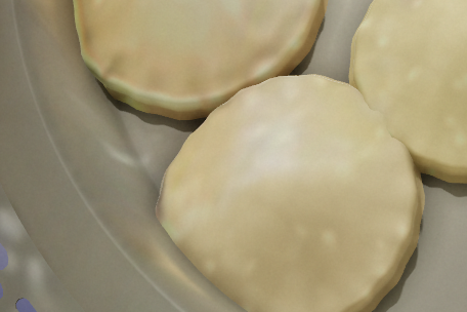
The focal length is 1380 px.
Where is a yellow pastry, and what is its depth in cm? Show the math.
Pixel: (311, 245)
Endpoints: (210, 112), (389, 291)
Size in pixels = √((389 - 210)² + (291 - 112)²) = 253 px
Real size ≈ 5.0 cm
Distance = focal length × real size / size in pixels = 1380 × 5.0 / 253 = 27.3 cm
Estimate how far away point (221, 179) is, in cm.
26.2
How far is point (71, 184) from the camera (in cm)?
25.2
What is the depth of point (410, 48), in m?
0.27
